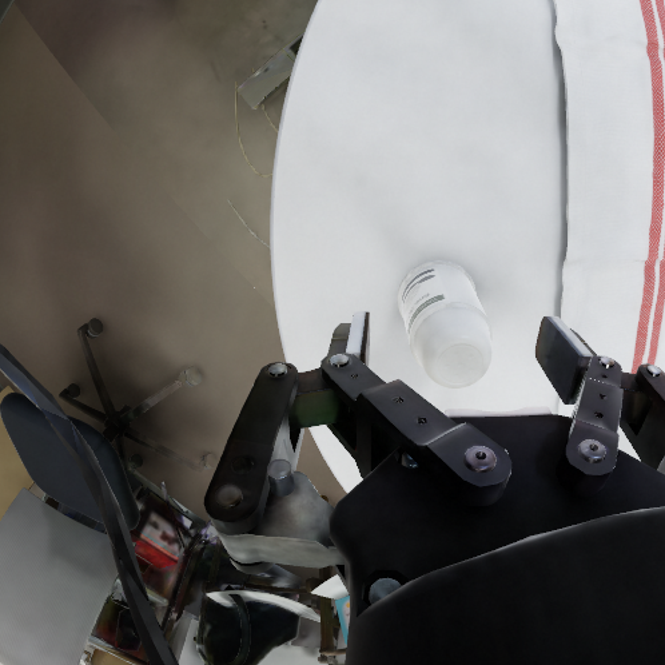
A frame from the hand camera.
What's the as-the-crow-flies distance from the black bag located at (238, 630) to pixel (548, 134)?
My estimate is 163.1 cm.
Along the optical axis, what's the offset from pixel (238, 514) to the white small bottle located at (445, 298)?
9.2 cm.
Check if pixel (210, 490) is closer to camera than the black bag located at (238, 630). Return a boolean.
true
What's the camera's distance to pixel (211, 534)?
Maybe 164.0 cm.
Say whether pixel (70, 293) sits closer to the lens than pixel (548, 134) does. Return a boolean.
false
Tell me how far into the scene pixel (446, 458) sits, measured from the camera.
6.8 cm from the camera.
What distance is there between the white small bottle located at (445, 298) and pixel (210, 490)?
I'd say 12.4 cm.
